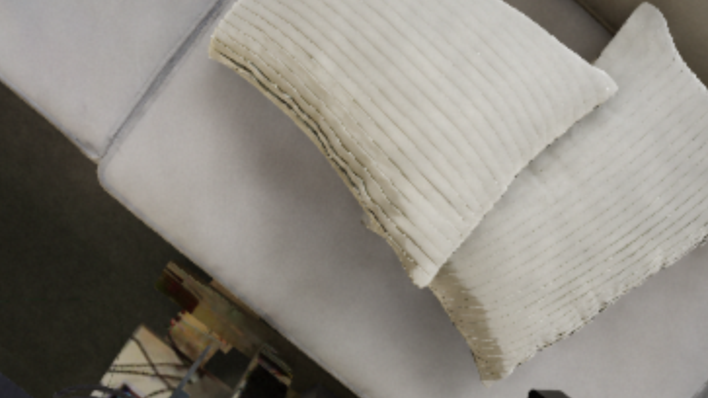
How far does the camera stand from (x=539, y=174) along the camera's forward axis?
1.778 feet

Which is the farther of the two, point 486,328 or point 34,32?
point 34,32

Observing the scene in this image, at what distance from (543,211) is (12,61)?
724mm

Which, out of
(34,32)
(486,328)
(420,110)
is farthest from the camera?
(34,32)

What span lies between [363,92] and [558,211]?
24.1 centimetres

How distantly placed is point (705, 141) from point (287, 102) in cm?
44.1

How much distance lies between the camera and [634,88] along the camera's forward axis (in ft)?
1.789

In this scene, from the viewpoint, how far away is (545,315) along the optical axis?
0.556m

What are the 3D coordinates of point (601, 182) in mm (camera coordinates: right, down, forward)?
(254, -16, 533)

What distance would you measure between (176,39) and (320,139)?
309 millimetres

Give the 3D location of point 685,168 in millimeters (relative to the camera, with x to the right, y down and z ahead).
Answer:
(343, -30, 546)

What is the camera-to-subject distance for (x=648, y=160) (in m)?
0.537

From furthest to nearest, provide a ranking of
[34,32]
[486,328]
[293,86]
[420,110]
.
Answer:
[34,32] → [486,328] → [293,86] → [420,110]

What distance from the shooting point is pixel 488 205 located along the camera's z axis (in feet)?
1.618

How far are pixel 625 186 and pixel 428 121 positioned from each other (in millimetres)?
227

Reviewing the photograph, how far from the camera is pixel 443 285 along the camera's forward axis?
22.88 inches

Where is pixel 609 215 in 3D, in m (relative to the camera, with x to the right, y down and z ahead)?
(0.263, 0.018, 0.535)

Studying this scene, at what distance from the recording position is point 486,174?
478 millimetres

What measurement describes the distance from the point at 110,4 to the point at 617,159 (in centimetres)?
66.4

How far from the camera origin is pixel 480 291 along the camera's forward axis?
55.5cm

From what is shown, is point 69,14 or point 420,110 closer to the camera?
point 420,110

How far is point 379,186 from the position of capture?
0.489 m

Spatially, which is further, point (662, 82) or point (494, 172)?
point (662, 82)
